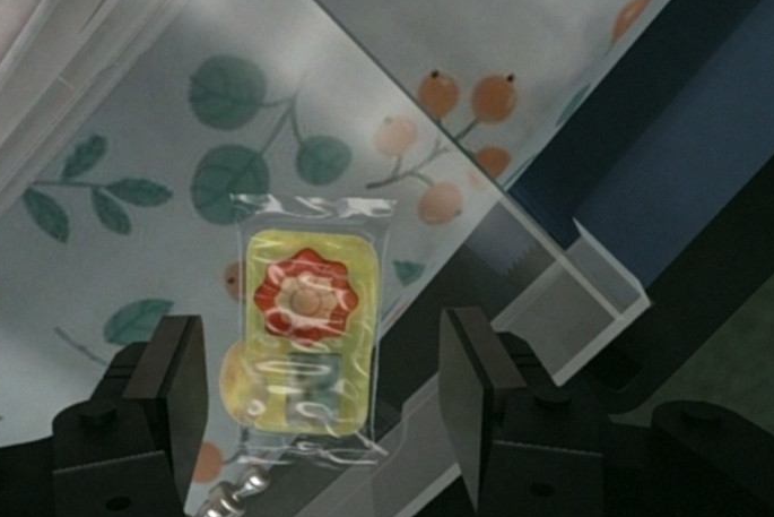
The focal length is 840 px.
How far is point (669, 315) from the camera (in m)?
1.058
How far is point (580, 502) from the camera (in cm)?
8.3
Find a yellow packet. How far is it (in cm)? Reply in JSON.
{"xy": [305, 263], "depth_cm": 19.1}
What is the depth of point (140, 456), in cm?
9.3
